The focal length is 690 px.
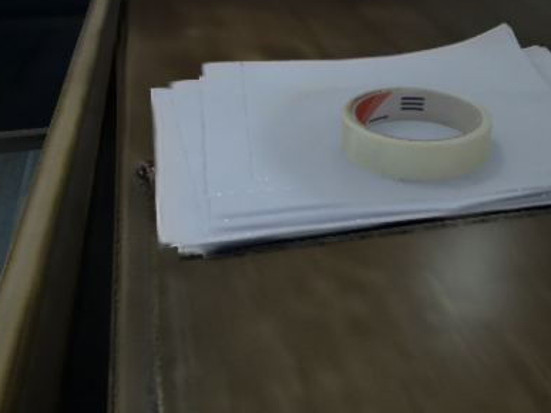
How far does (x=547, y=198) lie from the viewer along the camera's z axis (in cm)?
38.5

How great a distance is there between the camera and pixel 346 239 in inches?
14.32

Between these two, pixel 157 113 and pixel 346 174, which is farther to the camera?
pixel 157 113

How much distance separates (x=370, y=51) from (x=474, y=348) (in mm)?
395

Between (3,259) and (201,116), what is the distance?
133.1 centimetres

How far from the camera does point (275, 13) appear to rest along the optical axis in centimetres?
74.0

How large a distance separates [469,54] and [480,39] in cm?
2.2

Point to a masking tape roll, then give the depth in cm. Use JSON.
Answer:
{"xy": [452, 106], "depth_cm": 45.7}

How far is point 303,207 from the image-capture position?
384 mm

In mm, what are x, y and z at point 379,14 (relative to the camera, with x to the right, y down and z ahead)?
(110, -203, 732)

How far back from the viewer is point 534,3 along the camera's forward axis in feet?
2.510

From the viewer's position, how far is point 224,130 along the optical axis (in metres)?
0.473

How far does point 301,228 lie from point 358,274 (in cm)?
4.6

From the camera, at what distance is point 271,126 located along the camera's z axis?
0.475 meters

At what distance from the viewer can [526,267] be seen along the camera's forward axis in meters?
0.336

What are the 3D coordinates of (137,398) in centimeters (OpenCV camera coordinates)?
(-5.3, 7.4, 27.4)

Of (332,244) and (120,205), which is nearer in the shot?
(332,244)

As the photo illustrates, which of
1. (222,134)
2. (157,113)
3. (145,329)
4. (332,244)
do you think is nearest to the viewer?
(145,329)
